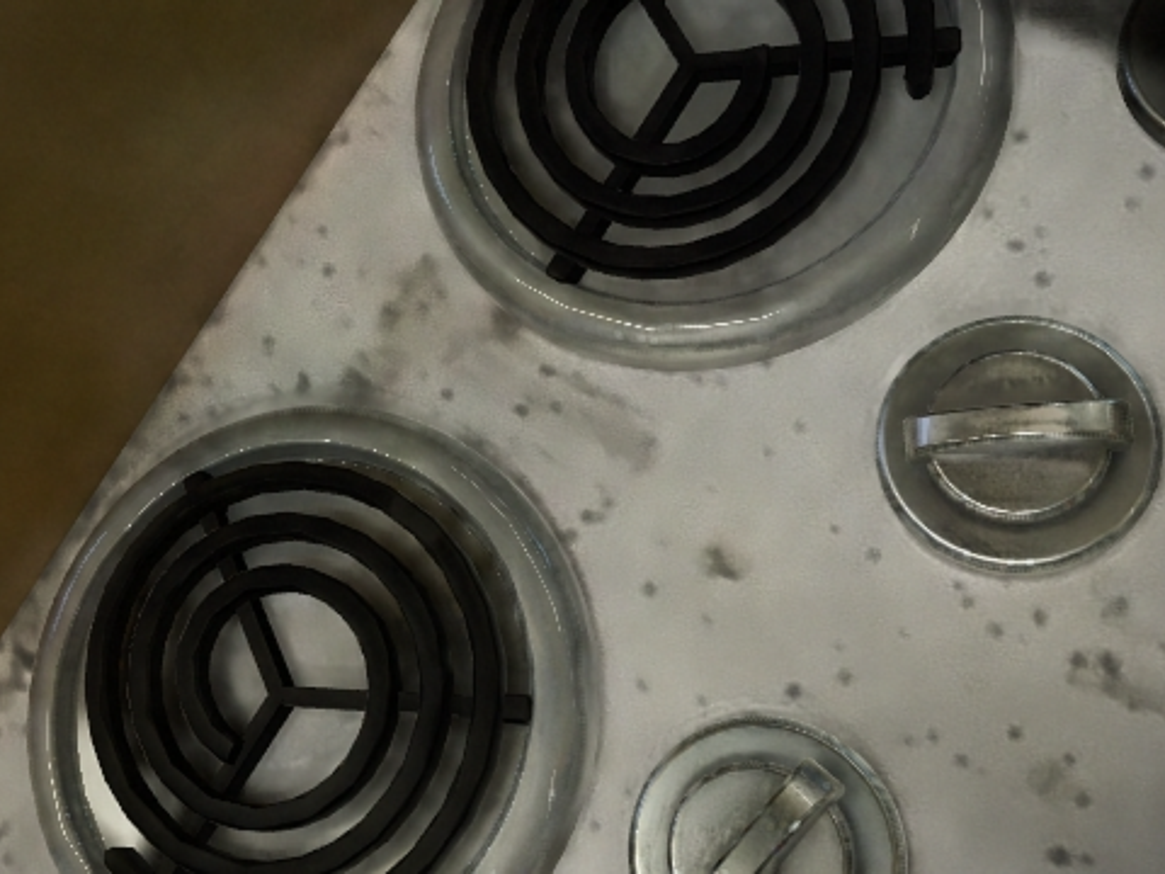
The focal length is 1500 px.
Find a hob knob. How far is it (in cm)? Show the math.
Position in the image: (989, 457)
Opposite edges: (951, 372), (1089, 496)
Size in pixels = √((1089 - 951)² + (496 - 372)²) = 186 px
True size ≈ 3.5 cm
Distance = focal length × true size / size in pixels = 1500 × 3.5 / 186 = 28.2 cm
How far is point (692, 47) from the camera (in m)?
0.338
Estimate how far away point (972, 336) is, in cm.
30.3
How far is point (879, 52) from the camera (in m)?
0.313
